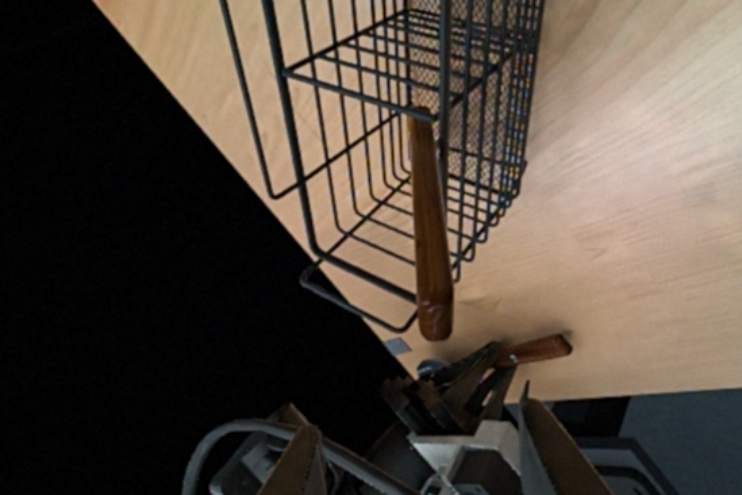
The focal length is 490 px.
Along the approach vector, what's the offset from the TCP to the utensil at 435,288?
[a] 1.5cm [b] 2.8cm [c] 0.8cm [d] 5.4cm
b
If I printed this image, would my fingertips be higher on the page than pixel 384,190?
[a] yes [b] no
b
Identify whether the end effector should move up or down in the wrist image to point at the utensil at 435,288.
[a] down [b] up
b
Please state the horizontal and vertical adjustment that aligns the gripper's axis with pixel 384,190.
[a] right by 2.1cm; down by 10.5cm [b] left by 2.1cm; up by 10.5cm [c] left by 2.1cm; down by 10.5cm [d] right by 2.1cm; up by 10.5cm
c
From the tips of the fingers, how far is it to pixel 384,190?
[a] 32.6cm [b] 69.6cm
a
